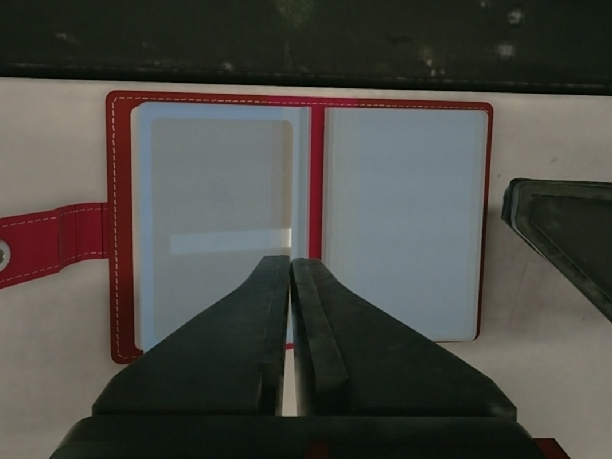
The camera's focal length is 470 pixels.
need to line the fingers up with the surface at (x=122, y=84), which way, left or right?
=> Left
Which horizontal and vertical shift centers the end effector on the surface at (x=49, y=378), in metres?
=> Left by 0.092 metres, down by 0.043 metres
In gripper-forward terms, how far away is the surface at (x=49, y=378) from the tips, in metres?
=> About 0.035 metres
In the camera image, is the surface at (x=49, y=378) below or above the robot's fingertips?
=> Below
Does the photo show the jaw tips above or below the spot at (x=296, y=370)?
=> Above
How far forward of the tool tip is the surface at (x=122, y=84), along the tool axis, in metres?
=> About 0.043 metres
